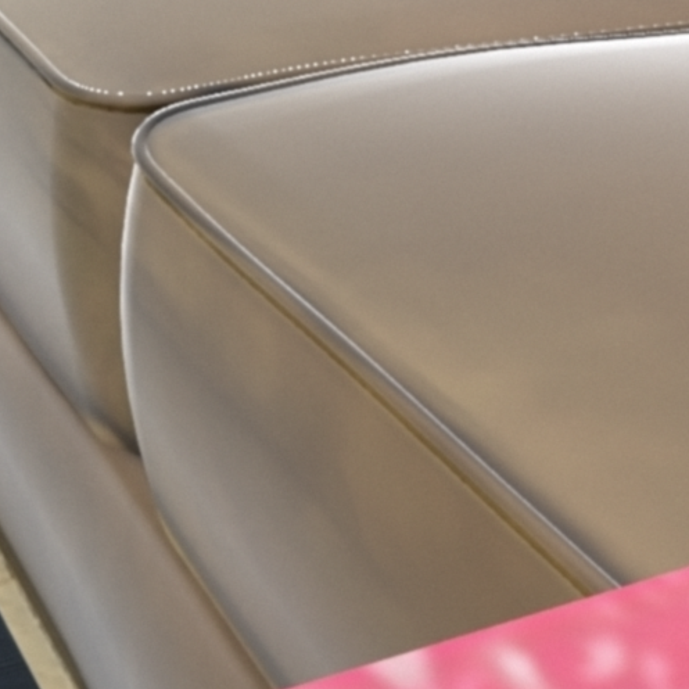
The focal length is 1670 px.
1. How far is the point at [451, 649] from me, looking through this camera (meters)?
Approx. 0.281 metres
2. In this picture, how far from the camera is the point at [670, 598] (meters)?
Approx. 0.295 metres
3. How far into the scene is the point at [390, 535], counting from the camera (meters)?
Approx. 0.501 metres
4. How far back from the lens is the point at [684, 74] (meters)?
Approx. 0.689 metres
